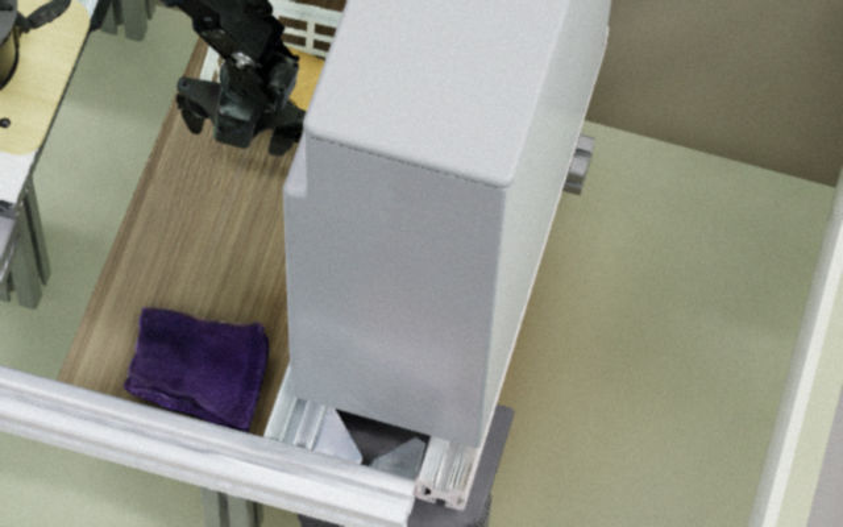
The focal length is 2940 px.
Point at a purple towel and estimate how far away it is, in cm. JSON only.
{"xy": [233, 366], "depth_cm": 230.3}
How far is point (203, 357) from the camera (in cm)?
230.3
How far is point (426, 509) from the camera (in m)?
2.270
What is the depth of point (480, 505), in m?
2.273
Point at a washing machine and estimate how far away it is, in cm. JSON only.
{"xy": [411, 203], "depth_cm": 192.0}
